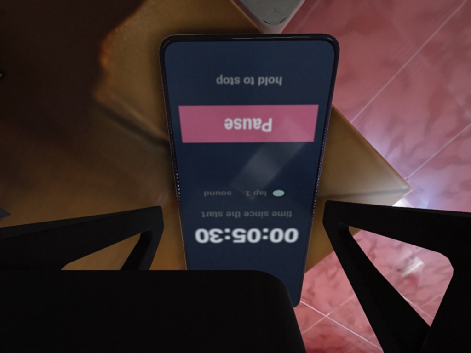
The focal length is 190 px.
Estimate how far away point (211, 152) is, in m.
0.10
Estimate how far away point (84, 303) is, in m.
0.02
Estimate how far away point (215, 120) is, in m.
0.09
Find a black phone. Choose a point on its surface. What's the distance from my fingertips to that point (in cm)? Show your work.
Where the fingertips would meet: at (243, 214), depth: about 10.8 cm
Black phone: at (254, 201), depth: about 10.7 cm
Forward = object depth - fingertip depth = 10.7 - 10.8 = -0.1 cm
Right of the fingertips: about 0.6 cm
Down from the fingertips: about -0.7 cm
Total distance = sqrt(forward^2 + right^2 + down^2) = sqrt((-0.1)^2 + 0.6^2 + (-0.7)^2) = 0.9 cm
